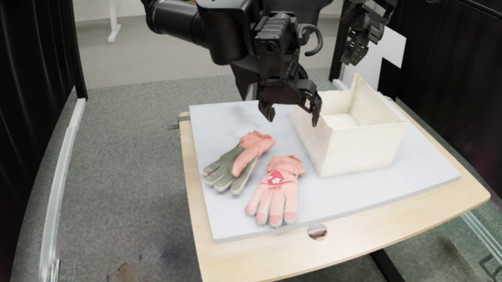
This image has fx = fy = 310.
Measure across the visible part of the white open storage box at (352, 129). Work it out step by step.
True span ≈ 25.3 cm
Endpoints: (307, 152), (393, 109)
Apparent span = √((393 - 307)² + (152 - 109)²) = 96 px
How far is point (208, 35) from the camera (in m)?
0.484
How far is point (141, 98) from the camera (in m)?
2.040
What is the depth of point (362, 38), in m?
0.822
